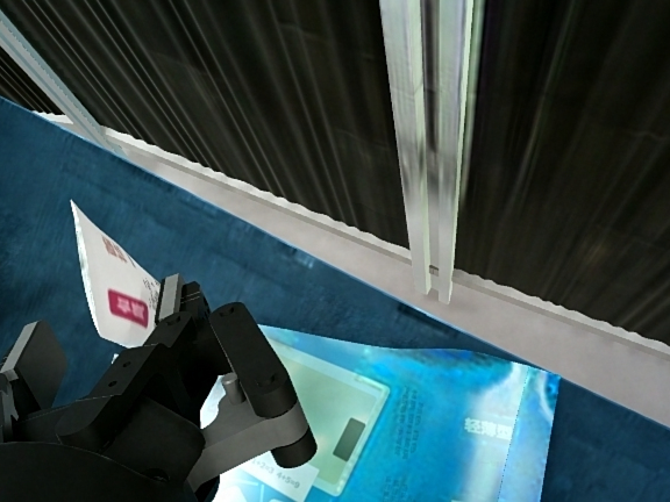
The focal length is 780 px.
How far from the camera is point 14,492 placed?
0.489 ft

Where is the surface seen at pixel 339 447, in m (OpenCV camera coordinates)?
(0.002, 0.105, 0.418)

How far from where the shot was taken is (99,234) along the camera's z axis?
298 mm

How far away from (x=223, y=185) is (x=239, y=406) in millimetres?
912

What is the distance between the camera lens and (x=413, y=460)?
0.412m

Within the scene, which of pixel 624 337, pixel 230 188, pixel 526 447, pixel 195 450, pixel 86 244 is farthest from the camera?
pixel 230 188

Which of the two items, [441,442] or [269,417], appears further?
[441,442]

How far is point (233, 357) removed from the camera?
216 mm

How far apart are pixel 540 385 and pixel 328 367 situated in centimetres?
11.2

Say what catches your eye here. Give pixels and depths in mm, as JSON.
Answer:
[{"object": "white floral tube", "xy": [123, 302], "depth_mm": 295}]

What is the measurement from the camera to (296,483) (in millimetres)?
414

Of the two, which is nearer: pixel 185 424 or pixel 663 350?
pixel 185 424

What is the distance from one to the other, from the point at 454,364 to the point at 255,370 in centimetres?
23.3

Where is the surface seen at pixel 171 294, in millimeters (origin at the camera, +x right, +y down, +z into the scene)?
(-57, 15, 271)

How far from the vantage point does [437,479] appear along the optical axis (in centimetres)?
40.7

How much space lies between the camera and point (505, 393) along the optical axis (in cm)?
41.2

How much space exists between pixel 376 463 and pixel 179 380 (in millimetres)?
205

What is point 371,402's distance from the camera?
423 millimetres
